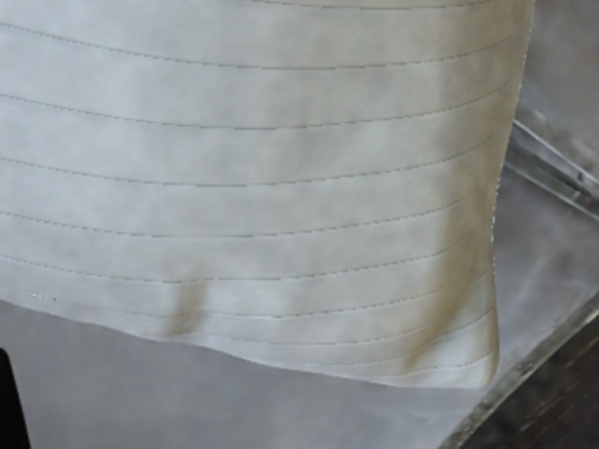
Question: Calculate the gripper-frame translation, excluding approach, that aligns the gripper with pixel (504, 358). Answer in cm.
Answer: right by 4.2cm / down by 17.0cm

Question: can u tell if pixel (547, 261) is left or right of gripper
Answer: right

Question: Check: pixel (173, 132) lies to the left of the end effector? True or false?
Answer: true

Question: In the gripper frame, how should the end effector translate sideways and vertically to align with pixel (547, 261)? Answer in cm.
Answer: right by 5.6cm / down by 12.2cm

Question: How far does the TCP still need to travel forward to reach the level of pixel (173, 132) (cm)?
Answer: 6.4cm

